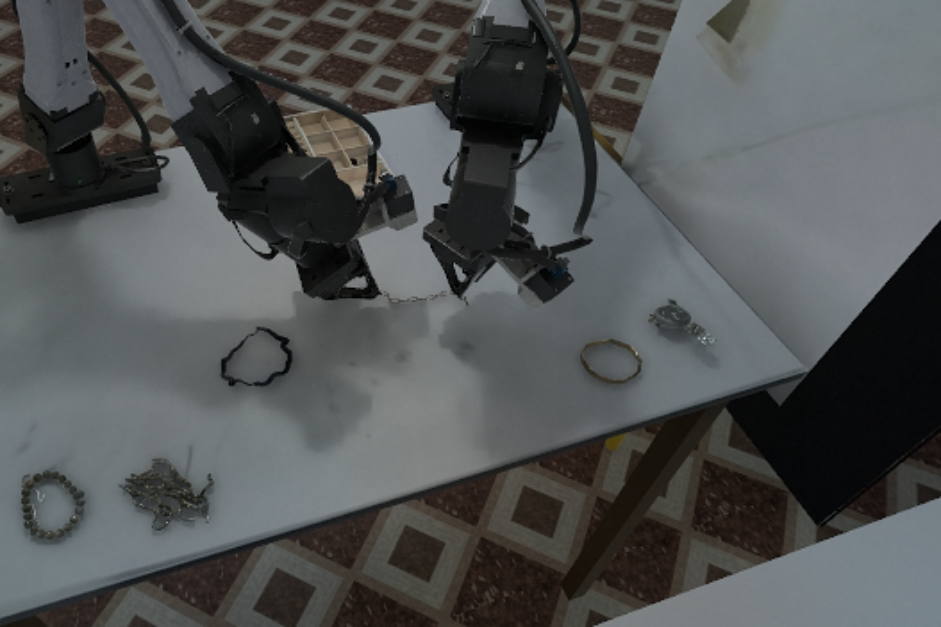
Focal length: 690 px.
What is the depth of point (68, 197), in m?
0.882
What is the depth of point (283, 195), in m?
0.609
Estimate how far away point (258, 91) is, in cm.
61.8
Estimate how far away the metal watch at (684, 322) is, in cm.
74.3
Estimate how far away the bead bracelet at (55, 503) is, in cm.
60.2
